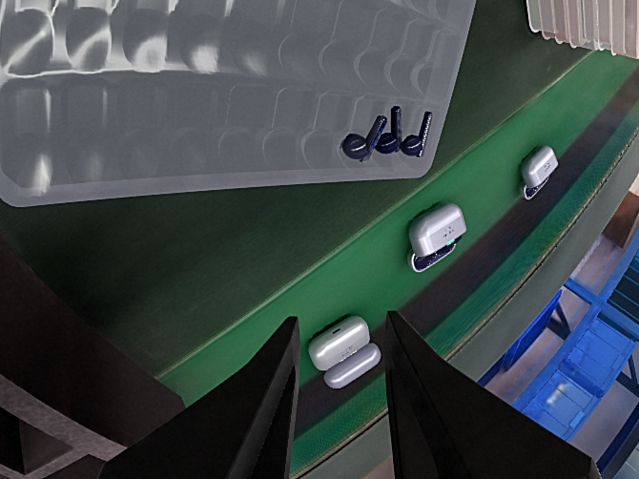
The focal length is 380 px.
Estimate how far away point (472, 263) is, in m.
0.450
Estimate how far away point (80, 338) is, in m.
0.165
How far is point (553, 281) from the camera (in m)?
0.840
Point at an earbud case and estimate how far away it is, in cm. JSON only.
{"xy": [440, 231], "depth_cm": 31.3}
